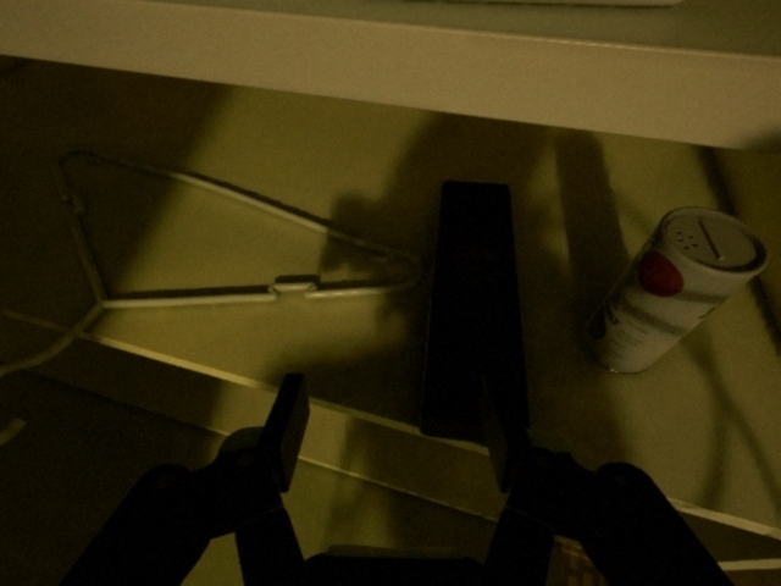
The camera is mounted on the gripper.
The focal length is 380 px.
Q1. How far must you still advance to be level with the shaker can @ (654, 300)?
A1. 2.9 centimetres

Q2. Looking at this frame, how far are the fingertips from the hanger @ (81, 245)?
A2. 27.1 centimetres

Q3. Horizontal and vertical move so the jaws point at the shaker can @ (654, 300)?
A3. right 11.9 centimetres, up 2.2 centimetres

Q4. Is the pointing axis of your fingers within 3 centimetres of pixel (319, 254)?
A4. no

